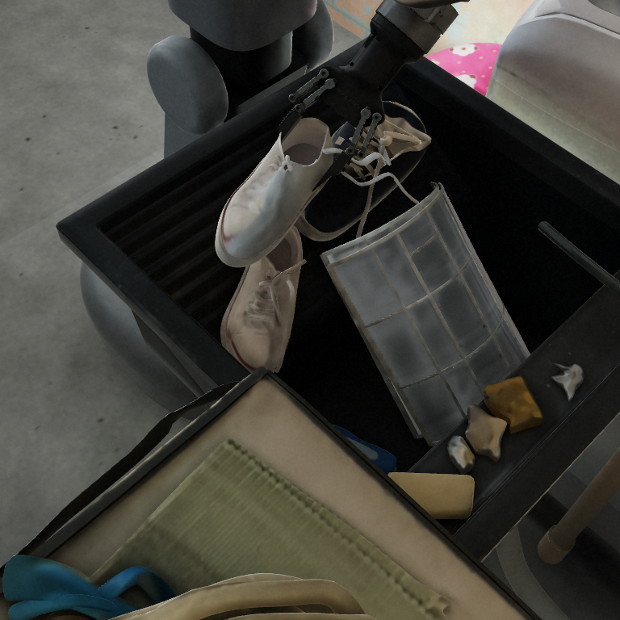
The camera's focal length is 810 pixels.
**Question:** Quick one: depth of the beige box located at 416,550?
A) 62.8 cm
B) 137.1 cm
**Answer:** A

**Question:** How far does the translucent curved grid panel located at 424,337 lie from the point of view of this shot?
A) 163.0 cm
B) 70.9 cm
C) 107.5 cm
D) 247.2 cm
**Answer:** C

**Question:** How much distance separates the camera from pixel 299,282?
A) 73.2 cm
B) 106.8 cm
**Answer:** B

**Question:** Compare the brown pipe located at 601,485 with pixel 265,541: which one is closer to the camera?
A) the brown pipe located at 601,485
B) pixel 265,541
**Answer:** B

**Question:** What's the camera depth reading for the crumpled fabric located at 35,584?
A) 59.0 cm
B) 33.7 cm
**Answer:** A

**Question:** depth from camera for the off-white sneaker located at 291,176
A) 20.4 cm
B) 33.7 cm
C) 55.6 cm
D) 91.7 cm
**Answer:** D

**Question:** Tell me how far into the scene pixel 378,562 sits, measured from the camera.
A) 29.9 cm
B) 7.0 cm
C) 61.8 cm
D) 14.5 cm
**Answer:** C

